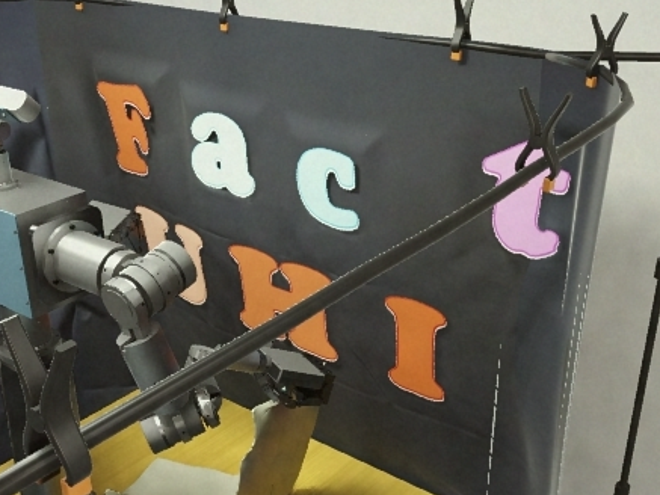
- From the viewpoint of this shot, is the spot at [207, 332] under 1 m away?
- no
- Estimate the distance between the camera and the spot at [373, 367]. No need to be exact.
- ~2.4 m
- What's the distance to the spot at [574, 224] from the camera position? No need to be exact.
- ~1.8 m
- How far is the spot at [373, 367] away from the spot at [600, 402]? No need to be exact.
- ~0.7 m
